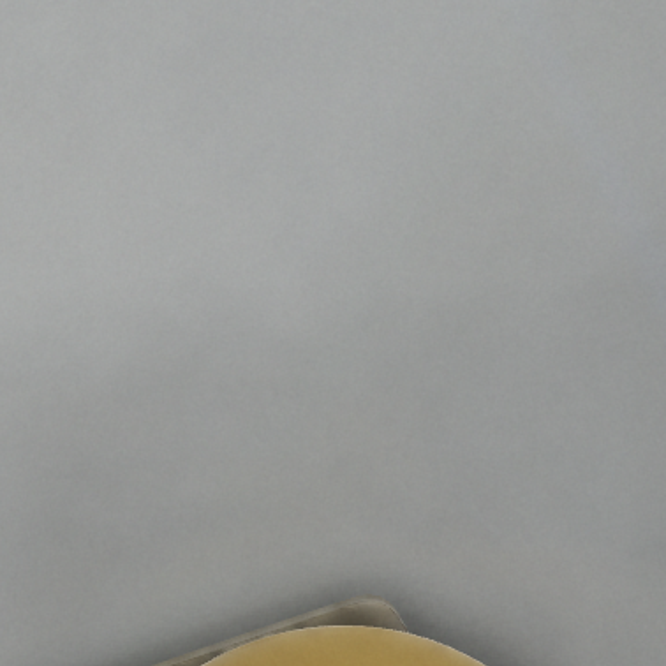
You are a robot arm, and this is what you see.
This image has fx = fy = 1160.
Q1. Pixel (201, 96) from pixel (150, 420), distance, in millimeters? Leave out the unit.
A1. 46

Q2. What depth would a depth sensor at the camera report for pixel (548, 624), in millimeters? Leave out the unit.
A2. 158

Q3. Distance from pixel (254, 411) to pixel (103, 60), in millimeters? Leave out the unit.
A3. 54

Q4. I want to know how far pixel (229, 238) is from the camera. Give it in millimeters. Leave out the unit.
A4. 163

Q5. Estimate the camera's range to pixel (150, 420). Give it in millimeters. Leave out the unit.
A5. 161

